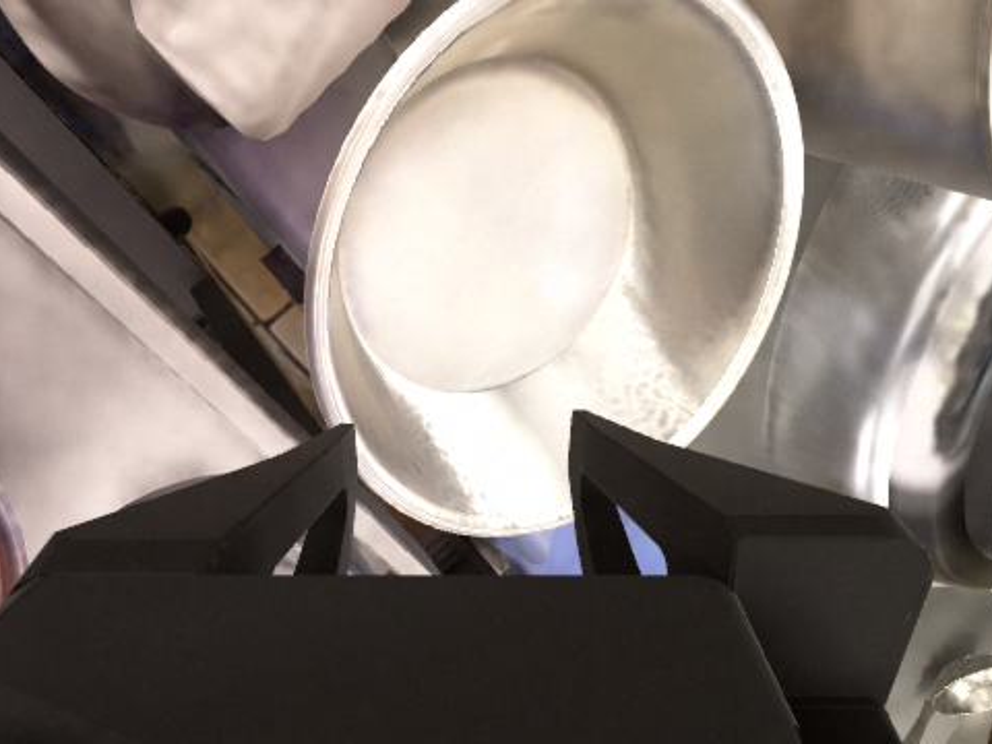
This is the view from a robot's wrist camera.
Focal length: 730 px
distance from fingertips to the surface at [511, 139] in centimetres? 13.6cm
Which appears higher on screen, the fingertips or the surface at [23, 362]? The surface at [23, 362]
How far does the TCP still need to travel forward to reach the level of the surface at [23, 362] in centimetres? 12.1cm
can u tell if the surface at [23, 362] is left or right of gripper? Left
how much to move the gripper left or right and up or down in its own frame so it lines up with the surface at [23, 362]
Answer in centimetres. 16.5cm to the left; 4.0cm down
